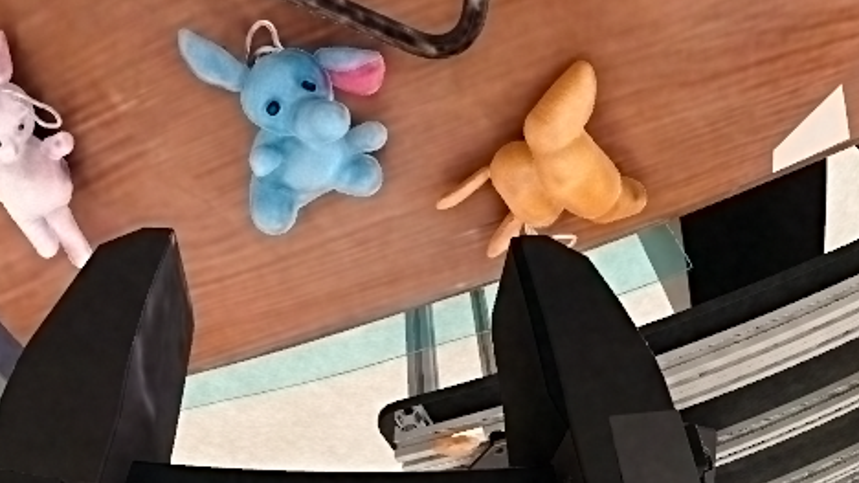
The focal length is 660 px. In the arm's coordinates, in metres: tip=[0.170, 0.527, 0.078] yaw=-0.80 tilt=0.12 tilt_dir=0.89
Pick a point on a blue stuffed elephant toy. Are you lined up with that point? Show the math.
Blue stuffed elephant toy: at (311, 133)
Spot straight below the gripper: (358, 31)
Gap right in the picture ≈ -0.016 m
Gap up in the picture ≈ -0.036 m
Picture right, in the arm's axes = (cos(yaw), sin(yaw)) = (cos(-0.80), sin(-0.80)) = (0.697, -0.717)
Picture up, in the arm's axes = (-sin(yaw), cos(yaw)) = (0.717, 0.697)
Move = gap right × picture right + gap up × picture up = -0.016 × (0.697, -0.717) + (-0.036) × (0.717, 0.697) = (-0.037, -0.014) m
Target = tip + move = (0.170, 0.527) + (-0.037, -0.014) = (0.133, 0.513) m
Length of the move = √((-0.037)² + (-0.014)²) = 0.040 m
Lined up (within 0.02 m)? 0.040 ≥ 0.02, so no
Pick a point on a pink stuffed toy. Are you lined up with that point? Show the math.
Pink stuffed toy: at (24, 168)
Spot straight below the gripper: (358, 31)
Gap right in the picture ≈ -0.145 m
Gap up in the picture ≈ -0.062 m
Picture right, in the arm's axes = (cos(yaw), sin(yaw)) = (cos(-0.80), sin(-0.80)) = (0.697, -0.717)
Picture up, in the arm's axes = (-sin(yaw), cos(yaw)) = (0.717, 0.697)
Move = gap right × picture right + gap up × picture up = -0.145 × (0.697, -0.717) + (-0.062) × (0.717, 0.697) = (-0.146, 0.061) m
Target = tip + move = (0.170, 0.527) + (-0.146, 0.061) = (0.024, 0.588) m
Length of the move = √((-0.146)² + 0.061²) = 0.158 m
Lined up (within 0.02 m)? 0.158 ≥ 0.02, so no
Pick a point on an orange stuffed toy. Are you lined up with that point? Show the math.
Orange stuffed toy: at (555, 177)
Spot straight below the gripper: (358, 31)
Gap right in the picture ≈ 0.077 m
Gap up in the picture ≈ -0.064 m
Picture right, in the arm's axes = (cos(yaw), sin(yaw)) = (cos(-0.80), sin(-0.80)) = (0.697, -0.717)
Picture up, in the arm's axes = (-sin(yaw), cos(yaw)) = (0.717, 0.697)
Move = gap right × picture right + gap up × picture up = 0.077 × (0.697, -0.717) + (-0.064) × (0.717, 0.697) = (0.008, -0.100) m
Target = tip + move = (0.170, 0.527) + (0.008, -0.100) = (0.178, 0.427) m
Length of the move = √(0.008² + (-0.100)²) = 0.100 m
Lined up (within 0.02 m)? 0.100 ≥ 0.02, so no
